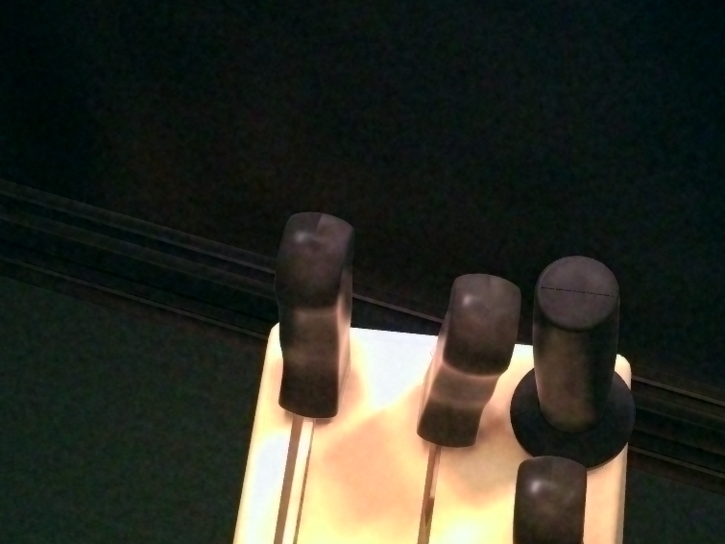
[request] The spot at pixel 167,110 vs the toy sharpening steel seen at 580,360: is the first one farther from the camera? (Y/N)
[reply] Y
[request] Estimate the camera's range to the toy kitchen knife seen at 473,334. Report lengths in mm. Reply in plain English.
[reply] About 532 millimetres from the camera.
[request] Depth reading at the toy paring knife seen at 563,479 (mm)? Reply in plain English.
[reply] The depth is 519 millimetres.
[request] Work out how far the spot at pixel 451,146 is from the camera's viewpoint. Report lengths in mm. Reply in plain English.
[reply] Depth: 812 millimetres.
[request] Are the camera and the spot at pixel 101,491 separated by more than 500 millimetres? (Y/N)
[reply] Y
